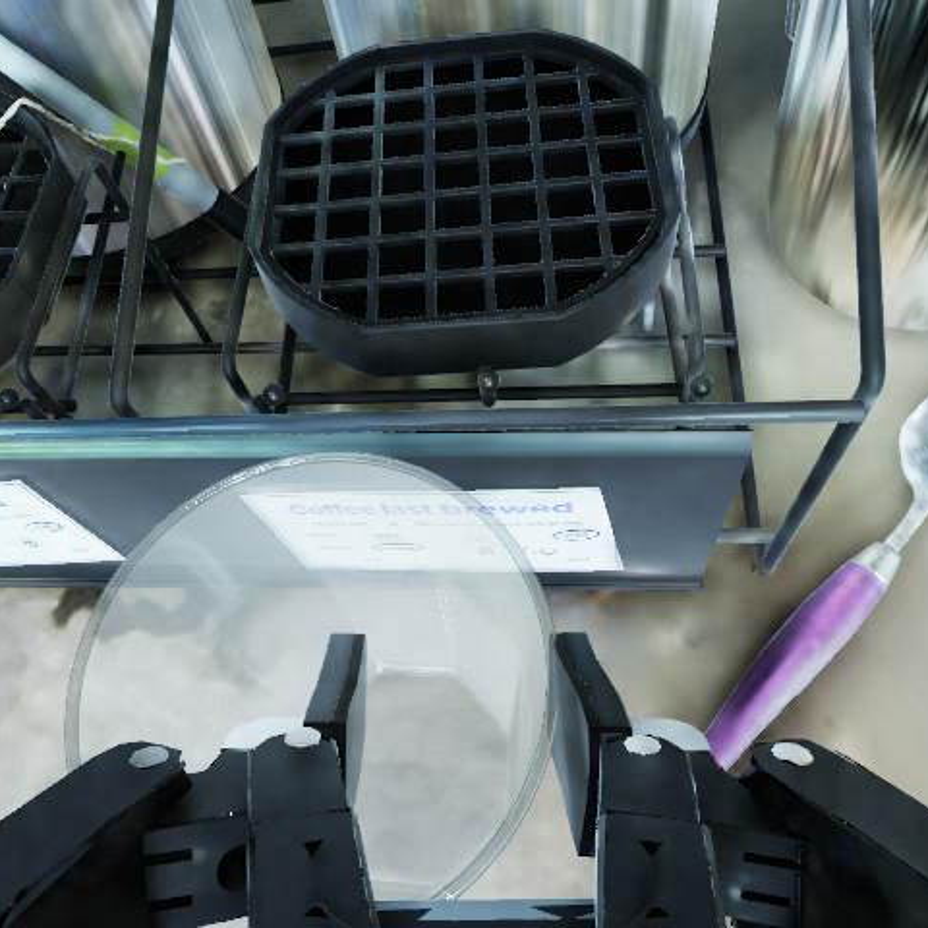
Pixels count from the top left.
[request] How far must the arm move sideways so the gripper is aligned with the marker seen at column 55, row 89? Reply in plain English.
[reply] The left/right gap between the gripper fingers and the marker seen at column 55, row 89 measures 4.8 inches left.
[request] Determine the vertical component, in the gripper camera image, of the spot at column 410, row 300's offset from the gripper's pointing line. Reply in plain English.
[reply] In the gripper's frame, the spot at column 410, row 300 sits relative to its pointing line, up or down, at 2.7 inches up.
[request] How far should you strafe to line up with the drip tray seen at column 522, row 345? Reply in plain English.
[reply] Lining my fingers up with the drip tray seen at column 522, row 345 takes a sideways move of 0.7 inches right.
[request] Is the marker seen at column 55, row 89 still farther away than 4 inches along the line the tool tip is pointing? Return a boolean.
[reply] True
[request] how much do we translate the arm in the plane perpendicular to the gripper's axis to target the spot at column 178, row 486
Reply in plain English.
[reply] In the wrist camera view, aligning the jaws with the spot at column 178, row 486 takes a move of 2.8 inches left and 0.8 inches up.
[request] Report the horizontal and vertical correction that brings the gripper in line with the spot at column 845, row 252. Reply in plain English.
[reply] The horizontal and vertical correction to target the spot at column 845, row 252 is 5.2 inches right and 3.2 inches up.
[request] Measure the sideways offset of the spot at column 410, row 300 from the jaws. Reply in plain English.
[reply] Relative to the jaws, the side-to-side position of the spot at column 410, row 300 is 0.4 inches left.
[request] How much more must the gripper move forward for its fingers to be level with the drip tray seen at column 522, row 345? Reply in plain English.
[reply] To be level with the drip tray seen at column 522, row 345, the gripper must still advance 2.1 inches.
